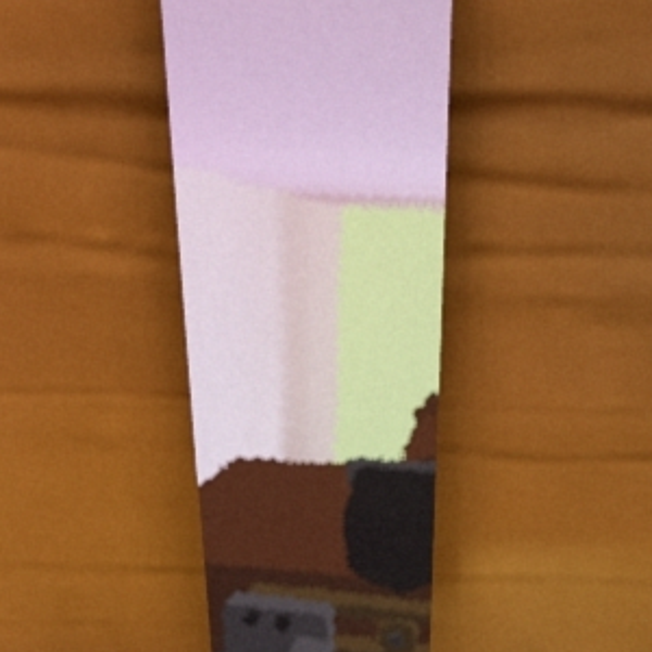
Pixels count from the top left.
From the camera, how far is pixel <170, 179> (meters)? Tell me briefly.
The distance between the lens and pixel <170, 179> is 0.094 meters.
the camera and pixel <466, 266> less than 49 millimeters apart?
No
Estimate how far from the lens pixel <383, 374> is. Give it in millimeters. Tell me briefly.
The range from the camera to pixel <383, 374> is 68 millimeters.
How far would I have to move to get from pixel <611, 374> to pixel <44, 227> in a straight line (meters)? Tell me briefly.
As the crow flies, pixel <611, 374> to pixel <44, 227> is 0.083 meters.
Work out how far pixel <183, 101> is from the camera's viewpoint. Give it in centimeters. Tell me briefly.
The distance between the lens and pixel <183, 101> is 6.7 centimeters.
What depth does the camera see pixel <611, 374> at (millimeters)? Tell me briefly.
Relative to the camera, pixel <611, 374> sits at a depth of 93 millimeters.
